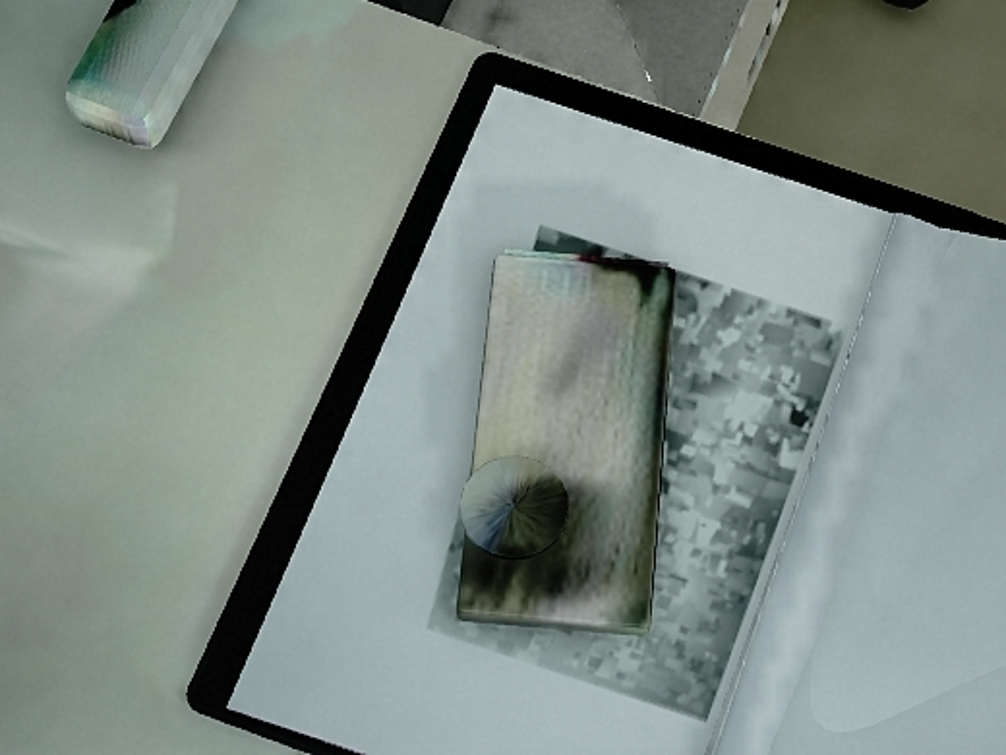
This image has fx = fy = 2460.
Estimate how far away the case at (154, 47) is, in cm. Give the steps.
Real size ≈ 4.6 cm
Opposite edges: (102, 19), (199, 72)
Size in pixels = √((199 − 102)² + (72 − 19)²) = 111 px
Depth = focal length × real size ÷ size in pixels = 2460 × 4.6 ÷ 111 = 101.9 cm
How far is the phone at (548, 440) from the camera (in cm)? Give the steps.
Real size ≈ 7.7 cm
Opposite edges: (474, 435), (663, 449)
Size in pixels = √((663 − 474)² + (449 − 435)²) = 190 px
Depth = focal length × real size ÷ size in pixels = 2460 × 7.7 ÷ 190 = 99.7 cm
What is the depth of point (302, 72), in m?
1.083
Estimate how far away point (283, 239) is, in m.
1.050
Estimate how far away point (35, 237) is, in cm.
104.6
